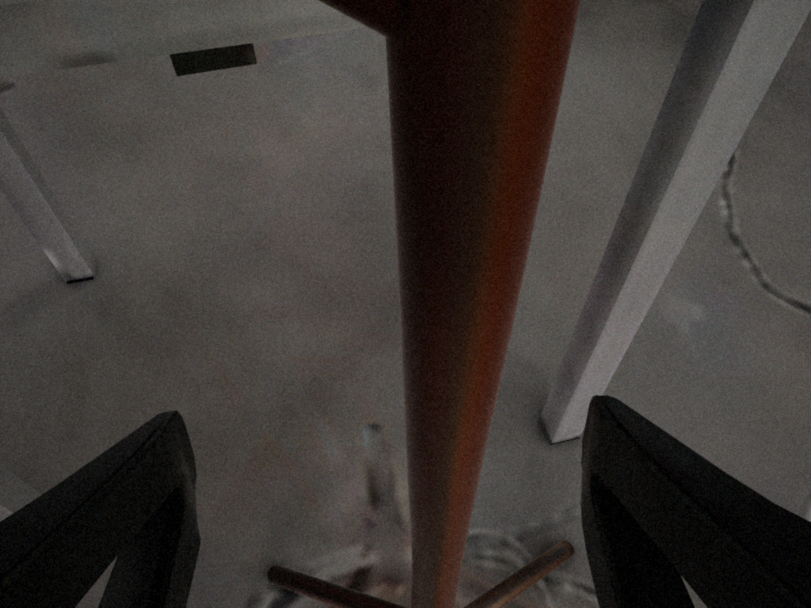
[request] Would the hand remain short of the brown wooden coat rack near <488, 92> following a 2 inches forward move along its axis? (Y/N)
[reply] N
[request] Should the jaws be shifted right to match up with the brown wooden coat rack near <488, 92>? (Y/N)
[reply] Y
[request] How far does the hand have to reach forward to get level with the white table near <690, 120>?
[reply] 14.8 inches
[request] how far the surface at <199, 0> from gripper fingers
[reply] 12.9 inches
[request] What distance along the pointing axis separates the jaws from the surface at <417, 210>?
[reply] 1.8 inches
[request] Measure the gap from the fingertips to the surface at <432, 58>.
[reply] 2.4 inches
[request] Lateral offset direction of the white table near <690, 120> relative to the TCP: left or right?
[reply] right
